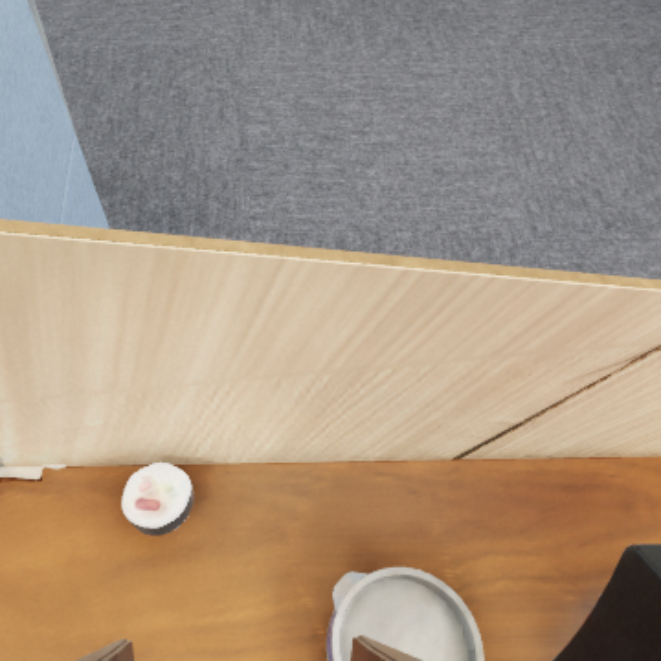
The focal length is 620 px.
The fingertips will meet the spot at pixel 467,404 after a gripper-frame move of 102 mm right, 10 mm down and 135 mm forward.
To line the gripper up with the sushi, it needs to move 47 mm left.
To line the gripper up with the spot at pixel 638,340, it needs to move 145 mm right.
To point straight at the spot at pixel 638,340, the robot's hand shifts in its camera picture up.
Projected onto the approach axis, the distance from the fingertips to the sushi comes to 143 mm.
